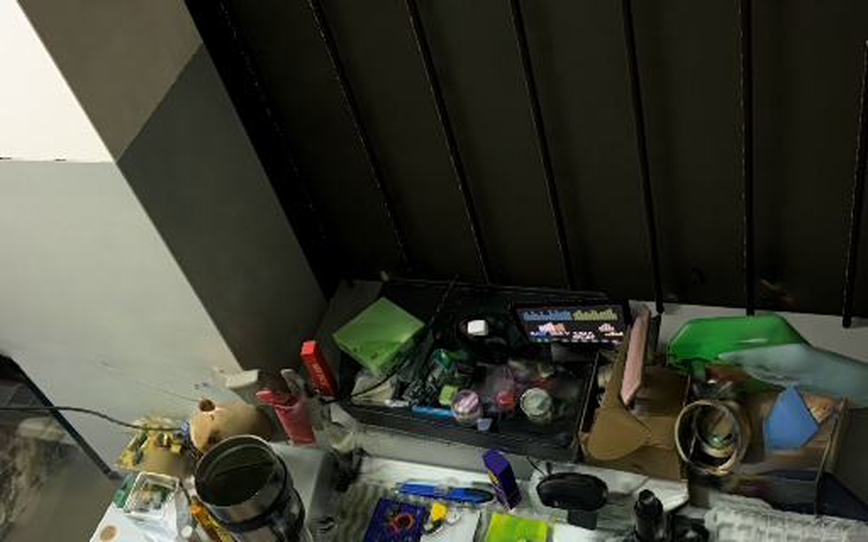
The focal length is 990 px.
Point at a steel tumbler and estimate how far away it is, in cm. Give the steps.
Pixel: (255, 508)
Opposite edges: (212, 519), (291, 479)
Apparent size = sqrt((291 - 212)**2 + (519 - 479)**2) = 89 px
Actual size ~ 10.3 cm
Distance = focal length * actual size / apparent size = 990 * 10.3 / 89 = 114.6 cm
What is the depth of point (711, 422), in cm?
112.6
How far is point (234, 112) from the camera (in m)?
1.253
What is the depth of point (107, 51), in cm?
102.9
